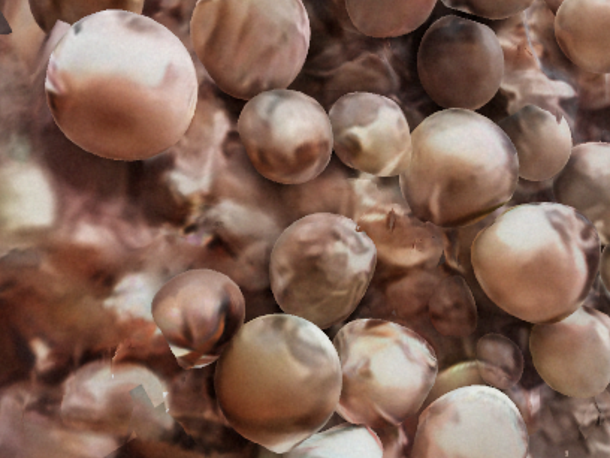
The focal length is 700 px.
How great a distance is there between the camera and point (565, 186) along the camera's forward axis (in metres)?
0.581

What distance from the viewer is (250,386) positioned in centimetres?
42.1

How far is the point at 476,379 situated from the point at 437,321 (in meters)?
0.051

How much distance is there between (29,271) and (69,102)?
0.378ft

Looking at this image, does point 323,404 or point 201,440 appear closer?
point 323,404

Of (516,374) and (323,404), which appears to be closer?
(323,404)

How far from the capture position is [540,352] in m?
0.541

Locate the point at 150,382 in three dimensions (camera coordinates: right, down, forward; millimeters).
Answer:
(-97, 96, 448)

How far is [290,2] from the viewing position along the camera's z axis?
47.4 centimetres

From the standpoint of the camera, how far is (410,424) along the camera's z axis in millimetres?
477

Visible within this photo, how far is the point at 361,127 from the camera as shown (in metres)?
0.487

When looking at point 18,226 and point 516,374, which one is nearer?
point 18,226

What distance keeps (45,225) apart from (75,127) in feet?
0.271

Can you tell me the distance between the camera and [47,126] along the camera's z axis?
0.472 m

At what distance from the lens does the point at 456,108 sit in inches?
20.74

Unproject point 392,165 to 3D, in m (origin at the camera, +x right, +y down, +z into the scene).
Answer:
(0.062, -0.045, 0.493)

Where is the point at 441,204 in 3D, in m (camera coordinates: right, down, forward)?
(0.099, -0.018, 0.504)

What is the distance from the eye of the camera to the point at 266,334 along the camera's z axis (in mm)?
433

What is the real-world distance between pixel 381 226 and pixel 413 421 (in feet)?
0.438

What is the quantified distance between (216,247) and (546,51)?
1.088 ft

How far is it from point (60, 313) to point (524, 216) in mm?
330

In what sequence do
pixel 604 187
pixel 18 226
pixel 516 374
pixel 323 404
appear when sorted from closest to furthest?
1. pixel 323 404
2. pixel 18 226
3. pixel 516 374
4. pixel 604 187

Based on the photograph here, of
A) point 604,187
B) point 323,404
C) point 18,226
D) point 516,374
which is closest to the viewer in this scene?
point 323,404
